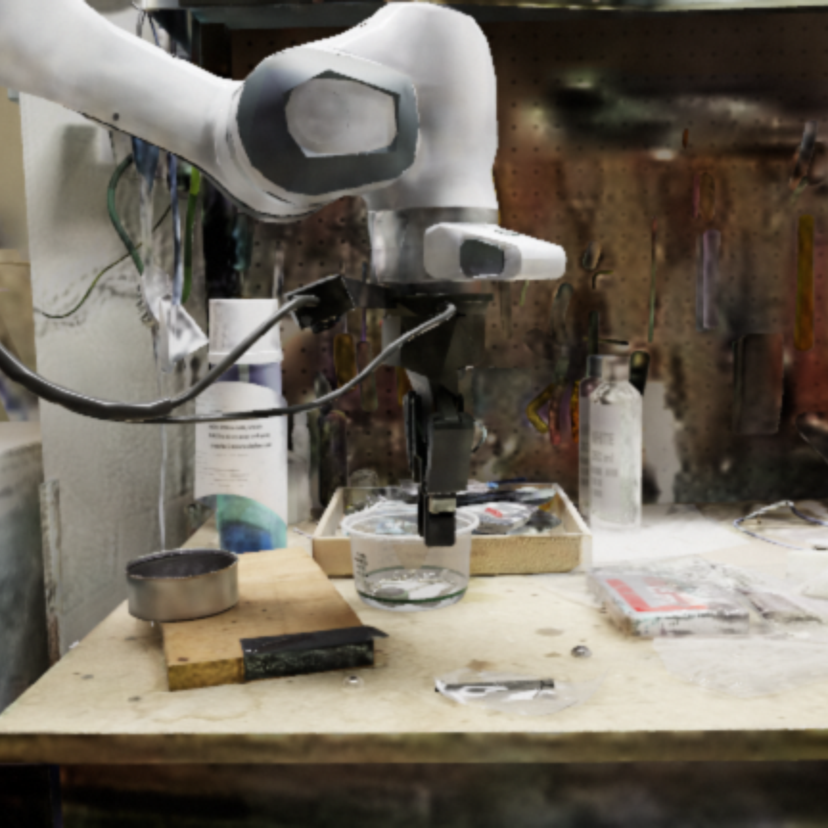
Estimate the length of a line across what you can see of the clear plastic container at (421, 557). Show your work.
Physical span ~ 9.6 cm
Edge pixels: (353, 557), (469, 557)
Span in the image = 469 - 353 = 116 px
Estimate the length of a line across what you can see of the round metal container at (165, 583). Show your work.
Physical span ~ 8.2 cm
Edge pixels: (126, 585), (239, 585)
Span in the image = 239 - 126 = 113 px
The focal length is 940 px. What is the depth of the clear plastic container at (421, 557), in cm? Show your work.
Depth = focal length * physical span / span in the image = 940 * 9.6 / 116 = 77.8 cm
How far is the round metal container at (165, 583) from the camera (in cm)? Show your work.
Depth = focal length * physical span / span in the image = 940 * 8.2 / 113 = 68.2 cm
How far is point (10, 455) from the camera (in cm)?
134.6
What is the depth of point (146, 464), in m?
1.195
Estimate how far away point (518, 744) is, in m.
0.549
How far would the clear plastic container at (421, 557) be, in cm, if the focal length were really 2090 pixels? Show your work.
Depth = focal length * physical span / span in the image = 2090 * 9.6 / 116 = 173.0 cm
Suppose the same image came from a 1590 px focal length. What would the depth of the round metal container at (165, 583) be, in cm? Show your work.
Depth = focal length * physical span / span in the image = 1590 * 8.2 / 113 = 115.4 cm
